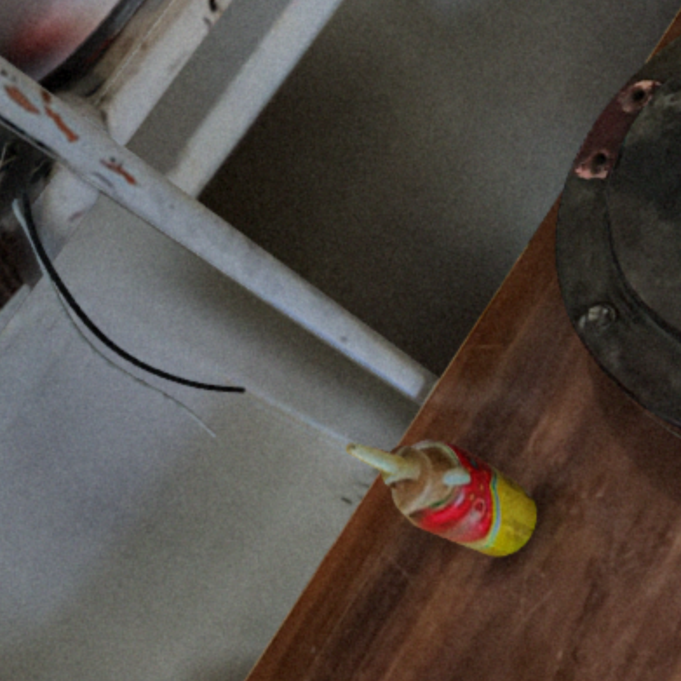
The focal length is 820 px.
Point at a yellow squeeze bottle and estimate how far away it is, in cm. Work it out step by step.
Position in the image: (432, 488)
Endpoints: (417, 525), (463, 449)
Size in the image = sqrt((463 - 417)^2 + (525 - 449)^2) = 89 px
True size: about 3.6 cm
Distance from the camera = focal length * true size / size in the image = 820 * 3.6 / 89 = 33.2 cm
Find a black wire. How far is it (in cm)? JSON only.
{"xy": [134, 361], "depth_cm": 29.3}
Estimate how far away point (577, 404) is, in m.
0.39
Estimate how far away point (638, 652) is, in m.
0.32
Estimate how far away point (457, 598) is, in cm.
37.5
